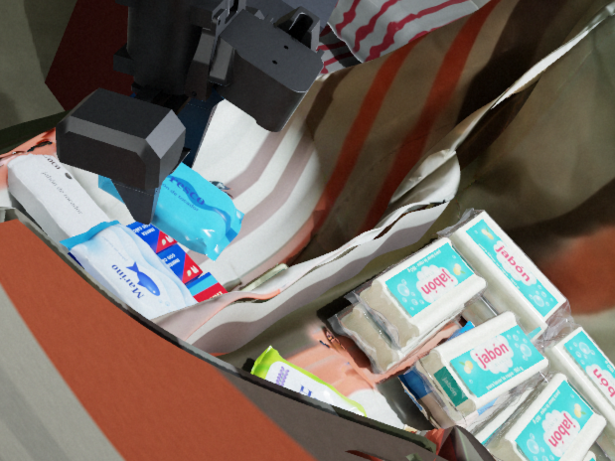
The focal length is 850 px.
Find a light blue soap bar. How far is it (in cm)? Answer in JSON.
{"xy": [215, 216], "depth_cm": 56.2}
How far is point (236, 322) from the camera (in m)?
0.603
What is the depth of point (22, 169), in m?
0.770
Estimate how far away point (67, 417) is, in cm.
30.6
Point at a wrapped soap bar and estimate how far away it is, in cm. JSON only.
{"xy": [443, 293], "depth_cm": 69.9}
